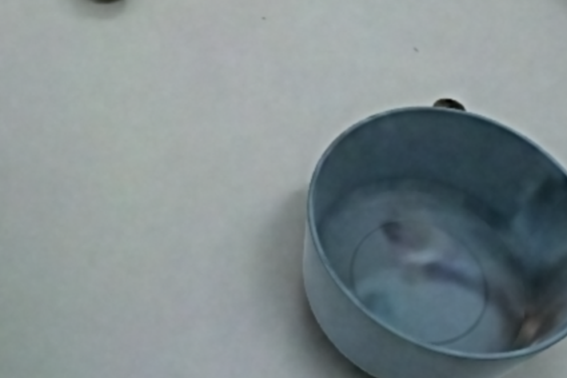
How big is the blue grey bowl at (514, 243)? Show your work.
Actual span ≈ 11.4 cm
Edge pixels: (365, 118), (517, 367)
Span in the image = √((517 − 365)² + (367 − 118)²) = 292 px
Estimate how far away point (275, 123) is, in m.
0.313
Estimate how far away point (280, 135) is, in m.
0.309
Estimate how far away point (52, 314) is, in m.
0.242
